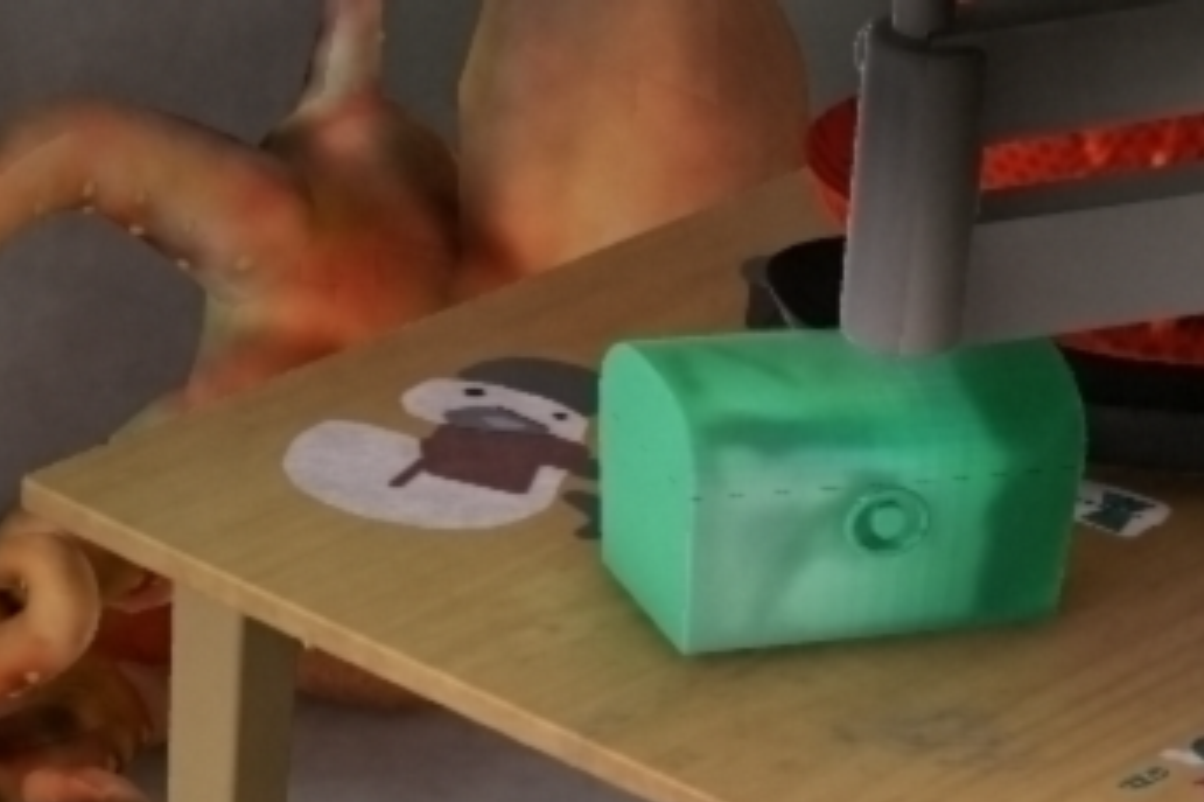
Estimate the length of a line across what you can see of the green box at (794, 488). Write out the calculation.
Real size ≈ 15.2 cm
Edges: (602, 500), (1081, 472)
Apparent size = √((1081 − 602)² + (500 − 472)²) = 480 px
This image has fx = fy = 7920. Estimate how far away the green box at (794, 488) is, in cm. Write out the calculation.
Depth = focal length × real size / apparent size = 7920 × 15.2 / 480 = 250.8 cm
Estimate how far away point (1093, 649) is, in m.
2.52
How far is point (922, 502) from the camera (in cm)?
248.3
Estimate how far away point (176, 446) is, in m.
2.58
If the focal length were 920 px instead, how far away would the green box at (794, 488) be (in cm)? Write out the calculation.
Depth = focal length × real size / apparent size = 920 × 15.2 / 480 = 29.1 cm
